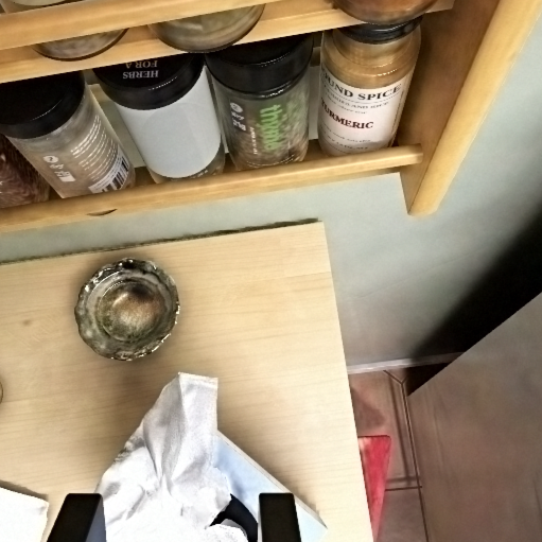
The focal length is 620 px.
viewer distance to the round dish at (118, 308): 22in.
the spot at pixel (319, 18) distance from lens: 10in.
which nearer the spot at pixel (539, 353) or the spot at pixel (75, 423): The spot at pixel (75, 423).
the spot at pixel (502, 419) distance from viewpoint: 31in.
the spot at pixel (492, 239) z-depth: 28in.
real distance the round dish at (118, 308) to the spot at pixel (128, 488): 9in.
